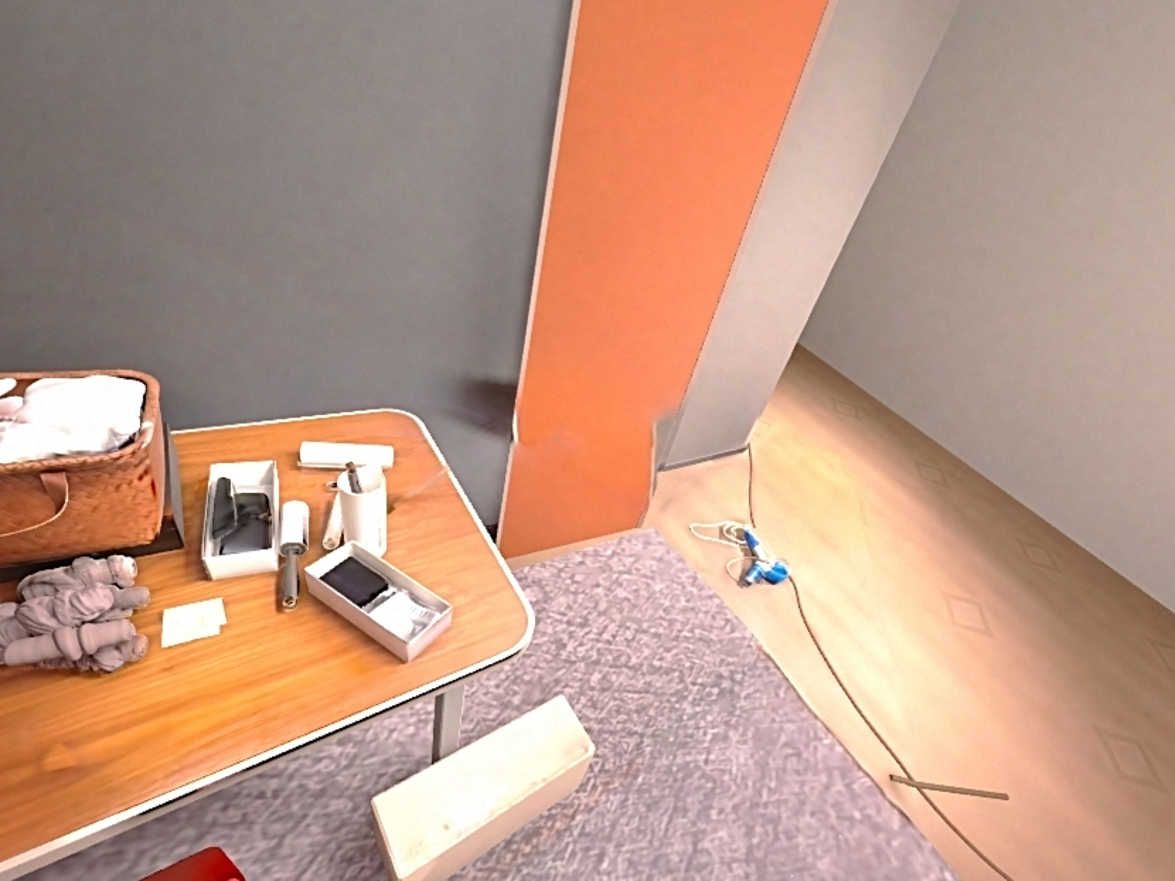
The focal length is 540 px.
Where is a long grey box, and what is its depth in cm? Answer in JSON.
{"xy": [416, 592], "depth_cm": 92.0}
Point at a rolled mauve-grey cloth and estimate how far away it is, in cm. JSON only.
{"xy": [75, 645], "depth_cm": 68.0}
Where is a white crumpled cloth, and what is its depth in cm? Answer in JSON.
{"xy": [31, 435], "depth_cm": 67.2}
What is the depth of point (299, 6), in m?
0.88
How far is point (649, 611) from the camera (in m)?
1.97
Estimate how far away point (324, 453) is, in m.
1.09
